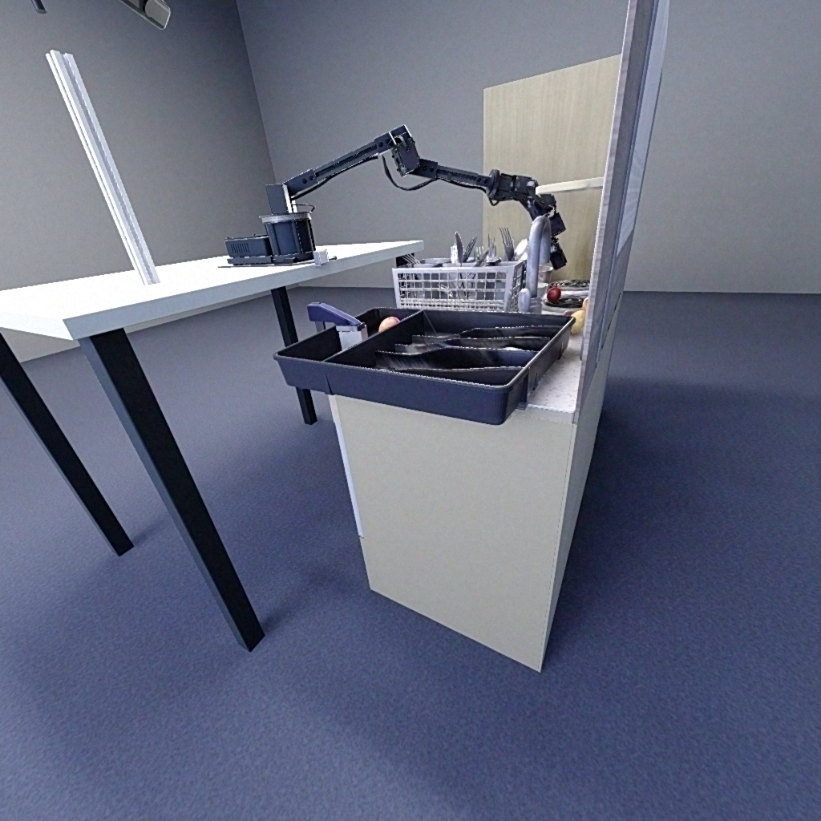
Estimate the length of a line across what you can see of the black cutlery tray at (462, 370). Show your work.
True size: about 39.3 cm
Opposite edges: (273, 354), (546, 371)
Size in the image = sqrt((546 - 273)^2 + (371 - 354)^2) = 274 px
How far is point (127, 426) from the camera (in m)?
0.519
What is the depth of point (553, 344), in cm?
48.9
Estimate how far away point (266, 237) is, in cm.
74.0
